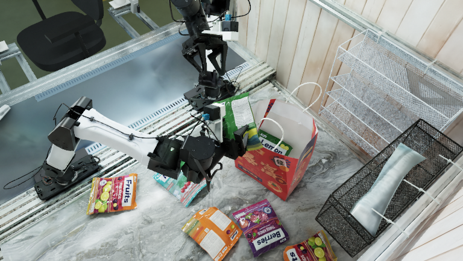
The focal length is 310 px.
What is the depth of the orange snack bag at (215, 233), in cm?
92.4
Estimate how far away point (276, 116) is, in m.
0.967
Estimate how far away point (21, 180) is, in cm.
105.5
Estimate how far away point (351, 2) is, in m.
0.934
